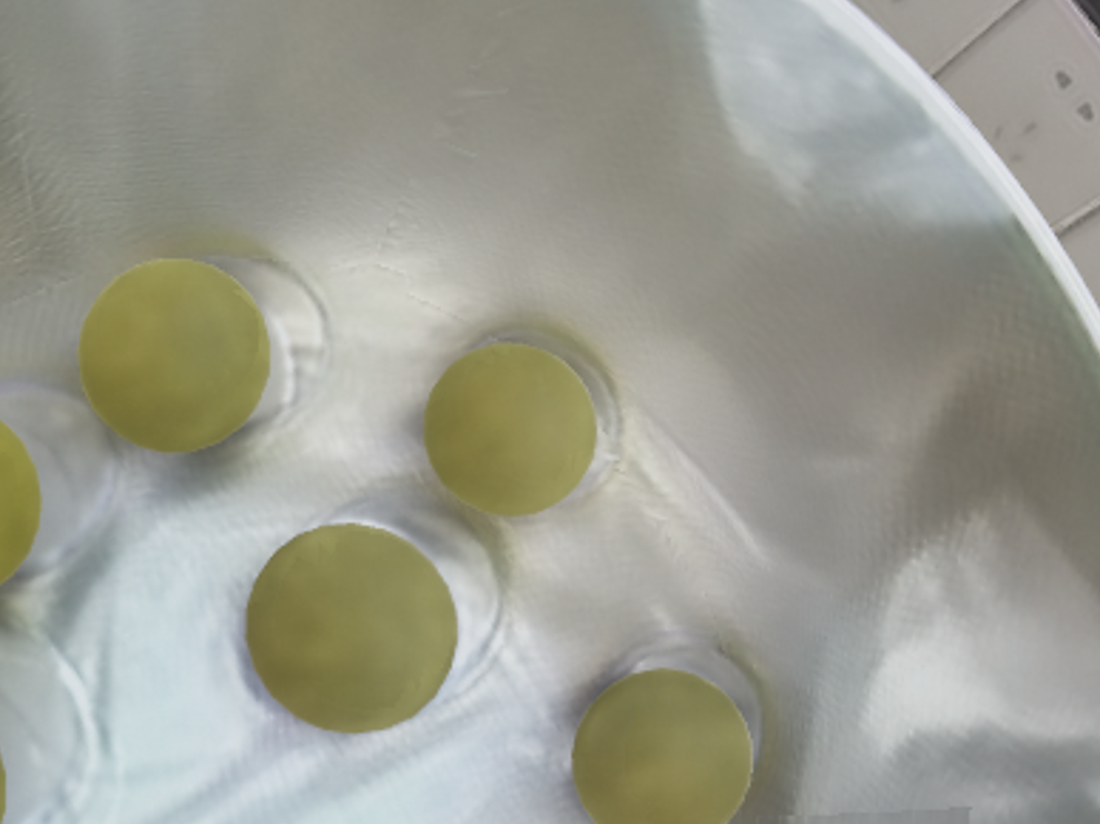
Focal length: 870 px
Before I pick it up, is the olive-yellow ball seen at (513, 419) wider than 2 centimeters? yes
